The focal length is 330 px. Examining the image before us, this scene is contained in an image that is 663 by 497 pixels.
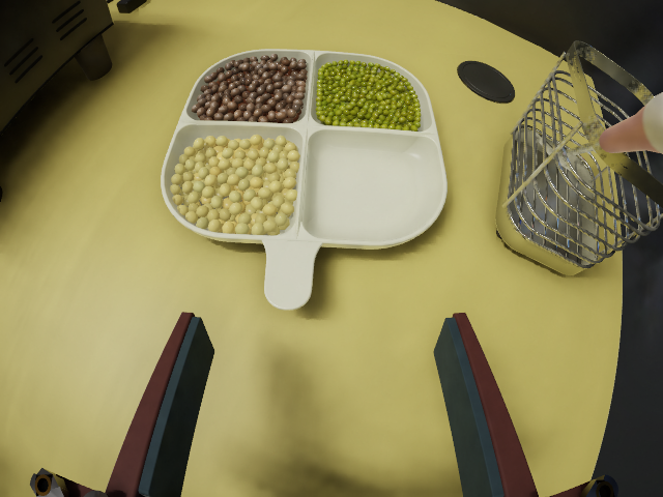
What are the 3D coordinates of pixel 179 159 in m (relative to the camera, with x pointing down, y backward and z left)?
(-0.054, -0.185, 0.093)

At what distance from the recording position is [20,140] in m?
0.200

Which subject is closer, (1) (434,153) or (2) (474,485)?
(2) (474,485)

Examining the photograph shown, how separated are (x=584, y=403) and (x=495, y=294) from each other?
3.94 inches

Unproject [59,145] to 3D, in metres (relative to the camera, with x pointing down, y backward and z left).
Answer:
(-0.084, -0.199, 0.221)

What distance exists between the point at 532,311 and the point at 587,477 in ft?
0.411

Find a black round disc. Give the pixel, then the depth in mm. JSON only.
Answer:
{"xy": [473, 72], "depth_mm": 256}

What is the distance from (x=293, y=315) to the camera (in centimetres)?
16.6

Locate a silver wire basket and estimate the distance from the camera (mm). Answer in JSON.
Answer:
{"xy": [550, 235], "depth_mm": 190}

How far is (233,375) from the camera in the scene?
0.152 meters

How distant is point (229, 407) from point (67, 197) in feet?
0.593

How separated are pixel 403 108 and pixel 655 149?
17.0 cm

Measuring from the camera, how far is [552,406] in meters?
0.153

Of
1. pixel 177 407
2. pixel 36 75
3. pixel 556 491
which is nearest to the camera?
pixel 177 407

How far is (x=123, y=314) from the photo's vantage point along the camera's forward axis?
0.157 metres

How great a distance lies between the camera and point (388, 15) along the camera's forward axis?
0.289 meters

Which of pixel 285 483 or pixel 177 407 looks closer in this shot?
pixel 177 407

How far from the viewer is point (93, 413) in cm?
13.4

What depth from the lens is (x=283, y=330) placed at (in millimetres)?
162
